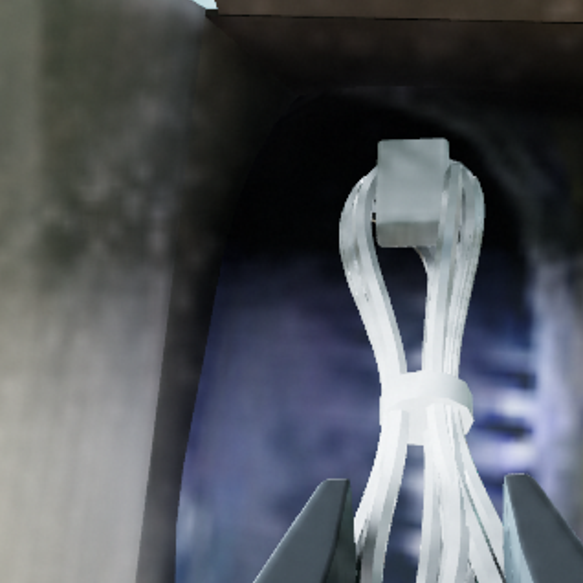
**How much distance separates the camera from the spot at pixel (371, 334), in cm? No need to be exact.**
14 cm

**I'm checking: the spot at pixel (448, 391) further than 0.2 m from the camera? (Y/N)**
N

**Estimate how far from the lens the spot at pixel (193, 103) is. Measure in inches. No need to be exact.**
8 in

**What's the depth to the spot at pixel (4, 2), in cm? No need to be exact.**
15 cm

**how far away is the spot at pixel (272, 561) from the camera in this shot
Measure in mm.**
90 mm

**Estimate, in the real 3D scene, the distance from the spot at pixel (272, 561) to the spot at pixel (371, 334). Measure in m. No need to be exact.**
0.05 m

